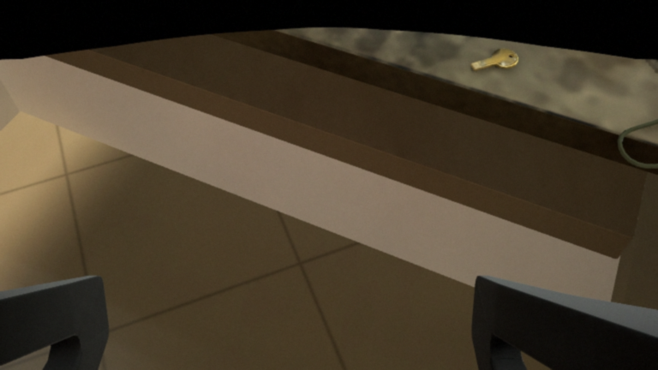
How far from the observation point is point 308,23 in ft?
0.058

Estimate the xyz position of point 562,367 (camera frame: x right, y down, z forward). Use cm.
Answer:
(3.2, 2.5, 8.7)

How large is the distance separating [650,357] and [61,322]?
9.3cm

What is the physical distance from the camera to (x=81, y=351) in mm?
120

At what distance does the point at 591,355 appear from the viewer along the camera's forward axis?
0.256 feet

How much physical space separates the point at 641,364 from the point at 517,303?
0.121 ft

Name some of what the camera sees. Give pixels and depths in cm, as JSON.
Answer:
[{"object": "small brass key", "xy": [497, 56], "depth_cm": 44.3}]

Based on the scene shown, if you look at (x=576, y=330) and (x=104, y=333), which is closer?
(x=576, y=330)

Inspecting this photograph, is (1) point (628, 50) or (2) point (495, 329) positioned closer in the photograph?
(1) point (628, 50)

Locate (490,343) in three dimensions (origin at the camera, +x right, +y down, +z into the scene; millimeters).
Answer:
(31, 30, 120)

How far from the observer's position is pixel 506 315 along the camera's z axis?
109 millimetres

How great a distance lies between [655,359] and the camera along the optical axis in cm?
6.4

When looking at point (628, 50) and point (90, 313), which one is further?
point (90, 313)

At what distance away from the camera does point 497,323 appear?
0.375 feet

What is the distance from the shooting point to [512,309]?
10.6 centimetres

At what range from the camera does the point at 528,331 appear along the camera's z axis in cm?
9.9

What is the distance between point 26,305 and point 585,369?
0.083m
